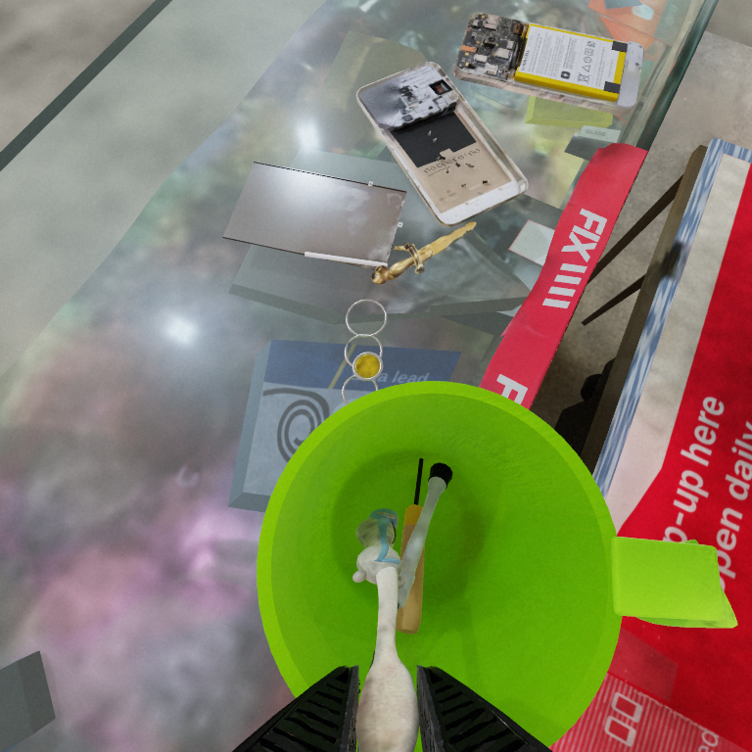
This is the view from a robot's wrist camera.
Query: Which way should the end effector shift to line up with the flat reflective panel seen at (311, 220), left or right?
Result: The flat reflective panel seen at (311, 220) lies to the gripper's left.
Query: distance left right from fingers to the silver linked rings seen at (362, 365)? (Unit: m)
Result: The lateral offset of the silver linked rings seen at (362, 365) from the gripper fingertips is 0.012 meters to the left.
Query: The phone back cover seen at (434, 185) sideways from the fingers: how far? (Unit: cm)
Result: To line the gripper up with the phone back cover seen at (434, 185), it needs to move 4.3 centimeters to the right.
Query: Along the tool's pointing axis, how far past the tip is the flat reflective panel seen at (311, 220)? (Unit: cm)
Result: In the pointing direction, the distance still to close between the jaws and the flat reflective panel seen at (311, 220) is 22.1 centimeters.
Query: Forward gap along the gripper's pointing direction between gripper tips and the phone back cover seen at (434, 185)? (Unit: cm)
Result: The gripper's remaining advance to be level with the phone back cover seen at (434, 185) is 23.1 centimeters.
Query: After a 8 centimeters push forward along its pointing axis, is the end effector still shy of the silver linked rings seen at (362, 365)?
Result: yes
